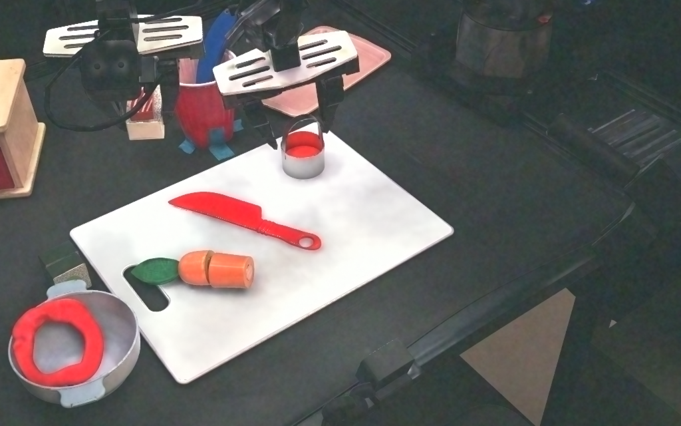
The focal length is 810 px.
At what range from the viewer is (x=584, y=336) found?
136.3 cm

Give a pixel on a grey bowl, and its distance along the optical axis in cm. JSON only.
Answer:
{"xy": [114, 372], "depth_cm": 73.5}

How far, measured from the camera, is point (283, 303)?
852 mm

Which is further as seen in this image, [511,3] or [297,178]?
[511,3]

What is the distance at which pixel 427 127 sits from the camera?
1.095 m

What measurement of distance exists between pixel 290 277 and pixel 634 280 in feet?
2.535

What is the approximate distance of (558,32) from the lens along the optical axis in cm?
115.4

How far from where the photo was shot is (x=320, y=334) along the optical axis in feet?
2.717

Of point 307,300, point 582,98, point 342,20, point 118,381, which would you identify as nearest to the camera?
point 118,381

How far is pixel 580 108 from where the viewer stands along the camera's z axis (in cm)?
112.7

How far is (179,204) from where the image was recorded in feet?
3.174

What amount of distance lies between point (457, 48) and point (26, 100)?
58.2 centimetres

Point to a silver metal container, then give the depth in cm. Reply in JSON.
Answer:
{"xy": [306, 168], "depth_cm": 99.4}

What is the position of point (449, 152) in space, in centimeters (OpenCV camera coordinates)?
(14.3, -7.9, 105.3)

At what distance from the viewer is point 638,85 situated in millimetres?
1140

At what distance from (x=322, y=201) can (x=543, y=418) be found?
838mm

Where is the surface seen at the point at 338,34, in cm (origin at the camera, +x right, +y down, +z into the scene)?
(-0.2, -19.0, 86.2)

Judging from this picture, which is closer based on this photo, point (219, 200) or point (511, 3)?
point (219, 200)

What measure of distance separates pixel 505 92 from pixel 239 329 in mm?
498
